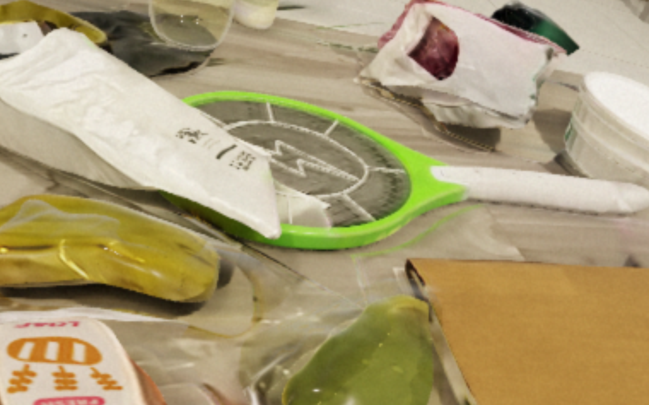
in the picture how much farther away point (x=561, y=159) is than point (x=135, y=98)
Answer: Relative to the camera, point (x=561, y=159) is deeper than point (x=135, y=98) by 0.298 m.
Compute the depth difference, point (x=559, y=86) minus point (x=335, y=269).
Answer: Depth-wise, point (x=559, y=86) exceeds point (x=335, y=269) by 0.470 m.
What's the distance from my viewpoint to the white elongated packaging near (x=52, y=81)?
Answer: The distance from the camera to the white elongated packaging near (x=52, y=81) is 0.416 m.
